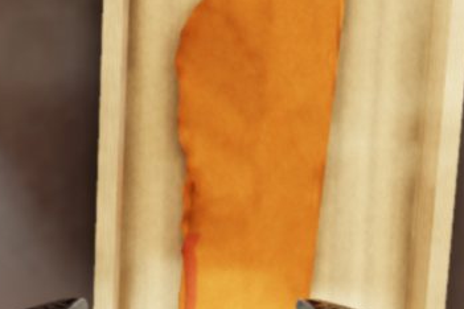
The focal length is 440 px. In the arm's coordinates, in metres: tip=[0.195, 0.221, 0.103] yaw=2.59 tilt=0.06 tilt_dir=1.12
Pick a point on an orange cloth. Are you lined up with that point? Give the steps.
Orange cloth: at (246, 94)
Spot straight below the gripper: (190, 226)
Gap right in the picture ~ 0.024 m
Gap up in the picture ~ 0.059 m
Picture right, in the arm's axes = (cos(yaw), sin(yaw)) = (cos(2.59), sin(2.59)) = (-0.852, 0.524)
Picture up, in the arm's axes = (-sin(yaw), cos(yaw)) = (-0.524, -0.852)
Move = gap right * picture right + gap up * picture up = 0.024 * (-0.852, 0.524) + 0.059 * (-0.524, -0.852) = (-0.051, -0.038) m
New position = tip + move = (0.195, 0.221) + (-0.051, -0.038) = (0.144, 0.183) m
Length of the move = sqrt((-0.051)**2 + (-0.038)**2) = 0.064 m
Lined up (within 0.02 m)? 0.064 >= 0.02, so no
